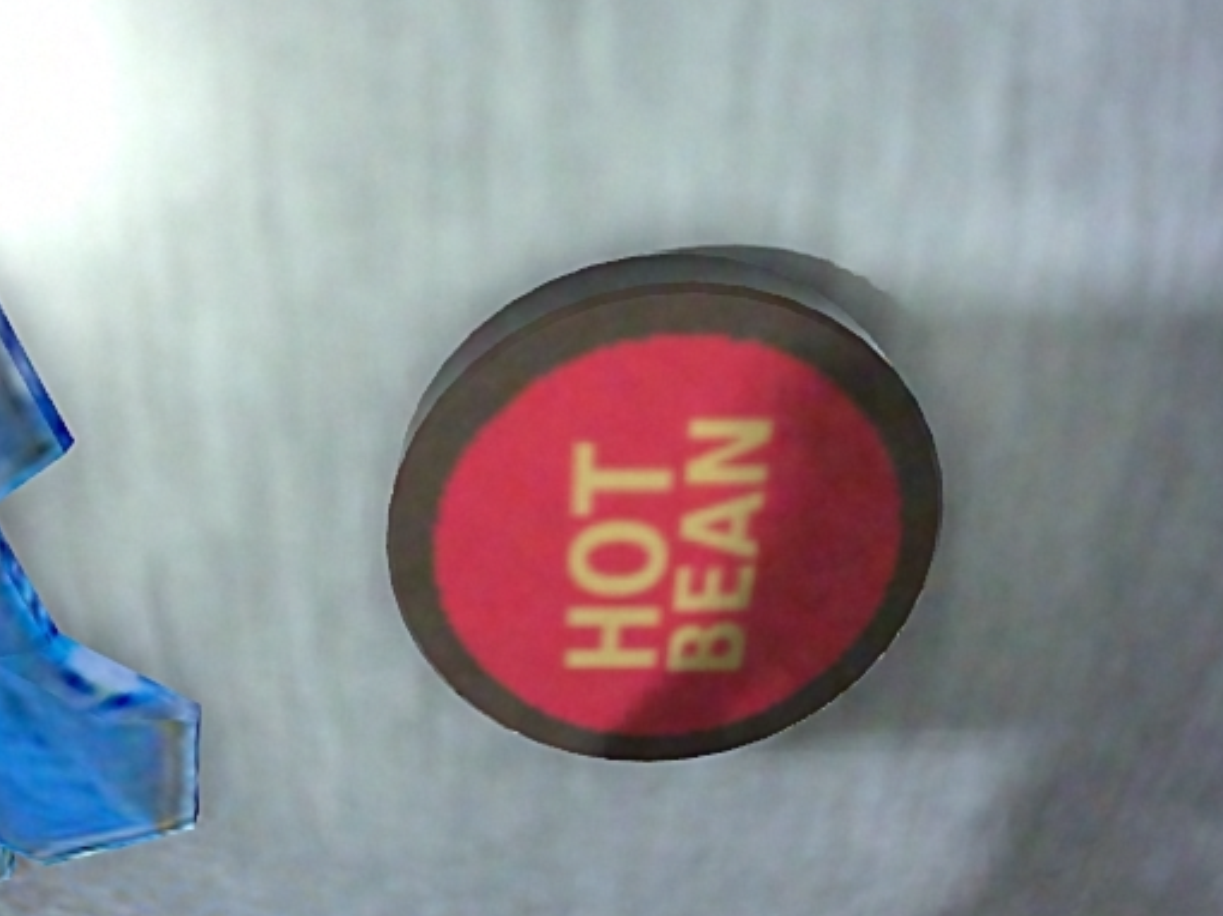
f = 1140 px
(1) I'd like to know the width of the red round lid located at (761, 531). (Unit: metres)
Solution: 0.070 metres.
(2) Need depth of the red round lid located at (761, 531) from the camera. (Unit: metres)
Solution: 0.137 metres.
